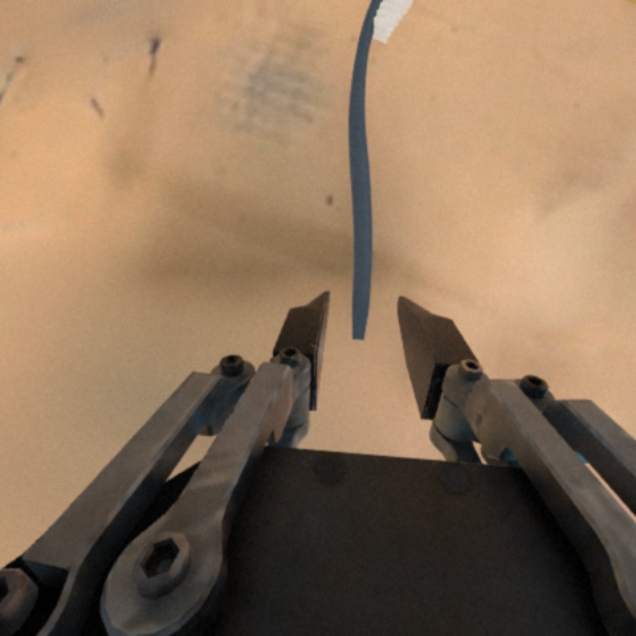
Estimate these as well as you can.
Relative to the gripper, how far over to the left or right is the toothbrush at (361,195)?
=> 0.2 cm left
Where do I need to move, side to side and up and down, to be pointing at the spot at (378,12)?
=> 0.4 cm right and 11.7 cm up
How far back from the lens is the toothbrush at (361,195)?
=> 13.5 cm
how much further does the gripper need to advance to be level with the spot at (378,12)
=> 6.8 cm
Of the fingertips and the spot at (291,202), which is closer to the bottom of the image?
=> the fingertips
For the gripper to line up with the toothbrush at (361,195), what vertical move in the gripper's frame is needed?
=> 4.2 cm up
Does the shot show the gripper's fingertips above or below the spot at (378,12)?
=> below
